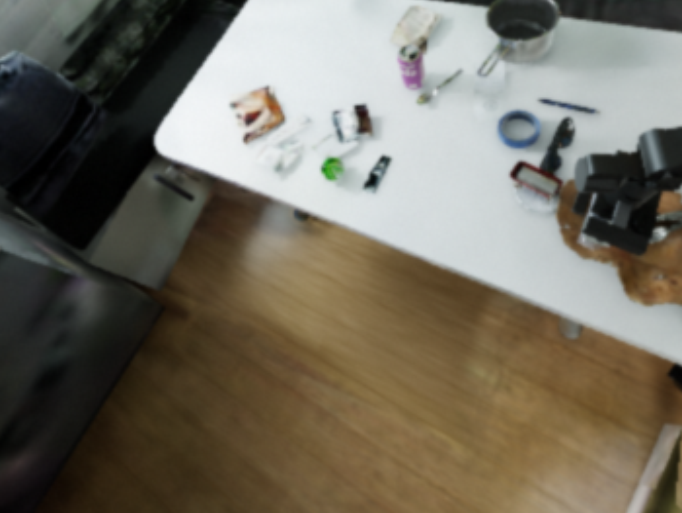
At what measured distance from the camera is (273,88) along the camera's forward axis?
1.307m

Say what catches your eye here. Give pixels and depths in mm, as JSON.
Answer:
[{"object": "brown wooden tray", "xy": [679, 252], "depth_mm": 915}, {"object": "silver metal pot", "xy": [511, 22], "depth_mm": 1151}]

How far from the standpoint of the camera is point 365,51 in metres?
1.263

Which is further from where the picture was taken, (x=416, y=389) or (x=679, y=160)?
(x=416, y=389)

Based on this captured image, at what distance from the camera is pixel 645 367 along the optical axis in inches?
61.44

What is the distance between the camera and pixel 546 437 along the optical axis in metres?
1.589

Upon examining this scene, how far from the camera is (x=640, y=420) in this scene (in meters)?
1.537

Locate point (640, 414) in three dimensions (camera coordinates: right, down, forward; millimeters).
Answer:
(873, 414, 1540)

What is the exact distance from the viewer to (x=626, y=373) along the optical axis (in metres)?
1.570

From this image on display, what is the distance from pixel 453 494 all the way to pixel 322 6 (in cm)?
159.2

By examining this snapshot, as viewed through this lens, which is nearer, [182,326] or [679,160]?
[679,160]

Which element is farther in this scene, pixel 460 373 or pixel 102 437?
pixel 102 437

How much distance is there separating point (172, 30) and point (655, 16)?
1862mm

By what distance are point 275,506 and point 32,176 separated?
138.9 centimetres

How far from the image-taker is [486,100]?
1.120 m

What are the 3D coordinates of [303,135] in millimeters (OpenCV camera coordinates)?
(-115, -364, 1238)

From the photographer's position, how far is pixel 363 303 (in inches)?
72.33

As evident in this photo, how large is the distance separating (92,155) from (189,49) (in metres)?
0.596
